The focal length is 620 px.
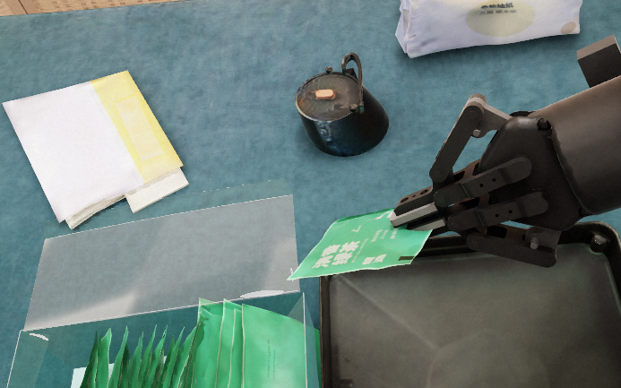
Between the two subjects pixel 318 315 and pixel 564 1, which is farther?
pixel 564 1

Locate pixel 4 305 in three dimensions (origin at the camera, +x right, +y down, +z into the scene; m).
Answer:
(-0.325, 0.118, 0.667)

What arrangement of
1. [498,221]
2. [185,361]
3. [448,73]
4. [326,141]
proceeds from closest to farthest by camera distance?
[498,221]
[185,361]
[326,141]
[448,73]

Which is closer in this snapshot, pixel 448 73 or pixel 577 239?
pixel 577 239

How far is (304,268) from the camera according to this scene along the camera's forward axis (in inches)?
17.92

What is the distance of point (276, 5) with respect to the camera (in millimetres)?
892

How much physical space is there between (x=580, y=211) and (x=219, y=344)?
0.295m

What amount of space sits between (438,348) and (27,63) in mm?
714

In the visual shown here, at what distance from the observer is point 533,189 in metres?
0.394

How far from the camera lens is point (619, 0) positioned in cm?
78.0

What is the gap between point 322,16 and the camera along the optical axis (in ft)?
2.822

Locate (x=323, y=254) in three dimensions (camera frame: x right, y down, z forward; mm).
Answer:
(9, 45, 457)

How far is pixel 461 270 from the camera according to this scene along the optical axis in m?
0.592

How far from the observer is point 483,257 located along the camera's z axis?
59.5cm

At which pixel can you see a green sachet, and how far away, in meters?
(340, 239), 0.463 meters

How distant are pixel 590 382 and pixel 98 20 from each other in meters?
0.817

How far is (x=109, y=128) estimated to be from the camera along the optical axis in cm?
78.7

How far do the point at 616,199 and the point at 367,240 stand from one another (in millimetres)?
166
